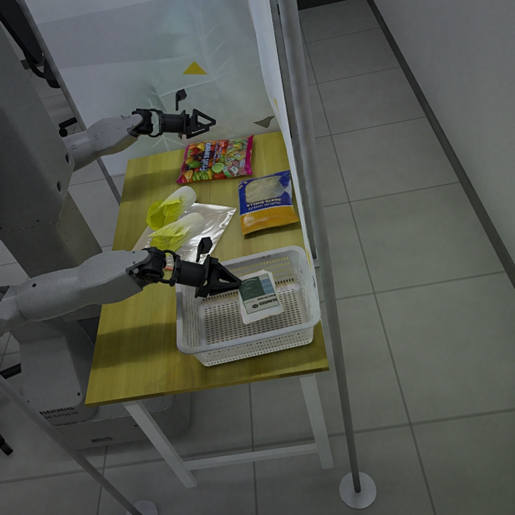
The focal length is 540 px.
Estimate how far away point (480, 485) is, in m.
1.718
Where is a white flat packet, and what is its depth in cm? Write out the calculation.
Pixel: (264, 299)
Edges: (239, 301), (276, 289)
Size in the image = √((276 - 239)² + (301 - 289)²) = 39 px
Actual size ≈ 9.5 cm
Depth = focal length · actual size / size in the image = 540 · 9.5 / 39 = 131.5 cm
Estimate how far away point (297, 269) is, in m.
1.420
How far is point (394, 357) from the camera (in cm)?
208.3
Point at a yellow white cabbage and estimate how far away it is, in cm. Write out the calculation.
Pixel: (167, 214)
Edges: (146, 221), (195, 194)
Size in the image = √((195 - 146)² + (221 - 194)²) = 56 px
Actual size ≈ 17.8 cm
Depth = focal length · actual size / size in the image = 540 · 17.8 / 56 = 171.6 cm
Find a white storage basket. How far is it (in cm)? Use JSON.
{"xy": [300, 287], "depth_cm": 143.0}
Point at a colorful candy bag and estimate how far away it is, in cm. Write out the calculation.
Pixel: (237, 163)
Edges: (181, 164), (251, 155)
Size in the image = √((251 - 181)² + (164 - 155)²) = 71 px
Actual size ≈ 24.6 cm
Depth = focal length · actual size / size in the image = 540 · 24.6 / 71 = 187.1 cm
